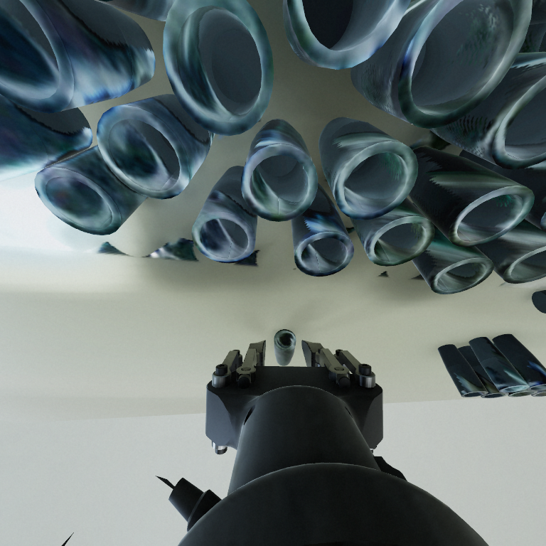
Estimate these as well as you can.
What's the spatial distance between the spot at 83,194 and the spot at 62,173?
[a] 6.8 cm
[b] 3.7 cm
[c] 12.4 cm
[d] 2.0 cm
d
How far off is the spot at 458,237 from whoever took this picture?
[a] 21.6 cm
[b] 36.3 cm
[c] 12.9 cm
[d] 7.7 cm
d
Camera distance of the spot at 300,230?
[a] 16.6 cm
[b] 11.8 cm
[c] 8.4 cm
c
